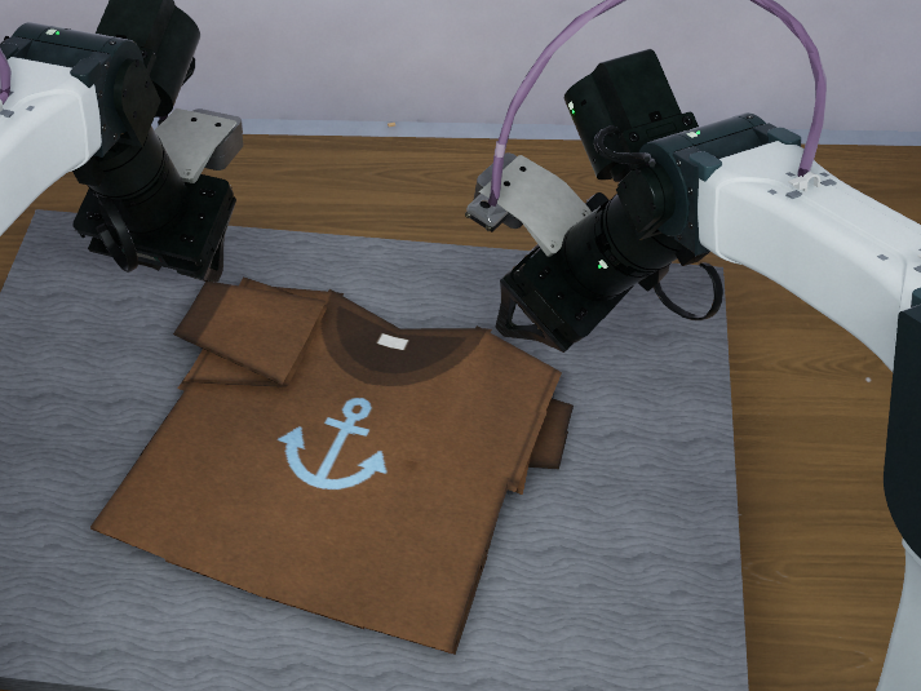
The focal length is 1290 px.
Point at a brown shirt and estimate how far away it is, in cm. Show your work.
Location: (337, 510)
Endpoints: (183, 391), (499, 509)
Size in pixels = sqrt((499 - 183)^2 + (509 - 391)^2) = 337 px
Physical size ≈ 26.3 cm
Distance = focal length * physical size / size in pixels = 1290 * 26.3 / 337 = 100.7 cm
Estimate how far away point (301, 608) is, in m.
0.89
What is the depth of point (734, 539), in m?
0.93
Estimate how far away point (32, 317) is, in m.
1.07
